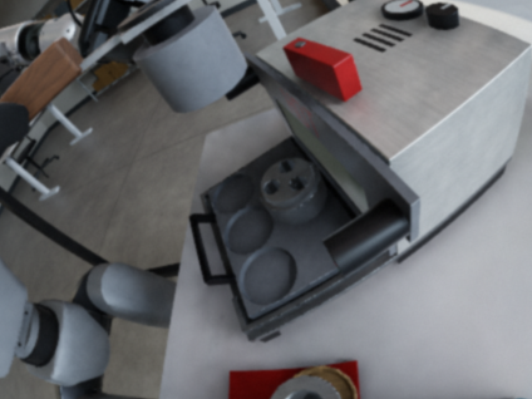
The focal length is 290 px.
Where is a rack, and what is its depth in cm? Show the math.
Pixel: (260, 221)
Opposite edges: (202, 276), (332, 193)
Span in pixels = √((332 - 202)² + (276 - 193)²) = 154 px
Actual span ≈ 11.2 cm
Distance from the camera = focal length × actual span / span in pixels = 290 × 11.2 / 154 = 21.1 cm
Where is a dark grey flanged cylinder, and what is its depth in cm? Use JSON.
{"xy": [175, 62], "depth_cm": 11.1}
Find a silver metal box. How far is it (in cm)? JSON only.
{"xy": [336, 84], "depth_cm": 12.2}
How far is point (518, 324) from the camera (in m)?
0.103
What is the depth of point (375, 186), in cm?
11.2
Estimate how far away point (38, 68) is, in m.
0.104
